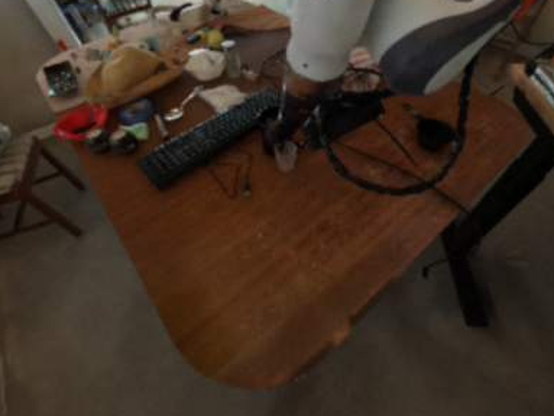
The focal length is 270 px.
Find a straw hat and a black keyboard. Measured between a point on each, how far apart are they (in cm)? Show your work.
Straw hat: at (107, 83), depth ≈ 82.4 cm
Black keyboard: at (198, 151), depth ≈ 68.9 cm
Difference across the image ≈ 38.6 cm
Depth difference = 82.4 − 68.9 = 13.5 cm
Distance = √(difference across the image² + depth difference²) = √(38.6² + 13.5²) = 40.9 cm
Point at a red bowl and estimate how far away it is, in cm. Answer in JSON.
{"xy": [78, 122], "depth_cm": 83.0}
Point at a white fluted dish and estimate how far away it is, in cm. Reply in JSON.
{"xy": [207, 64], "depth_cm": 98.6}
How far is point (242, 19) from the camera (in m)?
1.23
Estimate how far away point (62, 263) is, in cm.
147.7
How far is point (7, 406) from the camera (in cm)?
110.0
